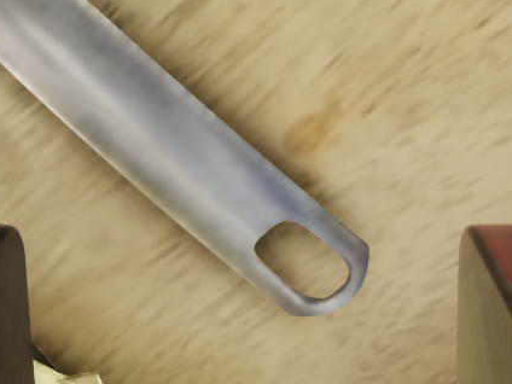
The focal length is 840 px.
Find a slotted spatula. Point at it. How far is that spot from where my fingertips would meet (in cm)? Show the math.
Where the fingertips would meet: at (238, 336), depth ≈ 7.3 cm
Slotted spatula: at (45, 46), depth ≈ 15.0 cm
Ahead = object depth − fingertip depth = 15.0 − 7.3 = 7.7 cm
Right of the fingertips ≈ -4.0 cm
Down from the fingertips ≈ -3.2 cm
Distance = √(ahead² + right² + down²) = √(7.7² + (-4.0)² + (-3.2)²) = 9.2 cm
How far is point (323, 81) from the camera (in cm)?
17.6
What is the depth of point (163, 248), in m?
0.184
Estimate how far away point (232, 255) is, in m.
0.176
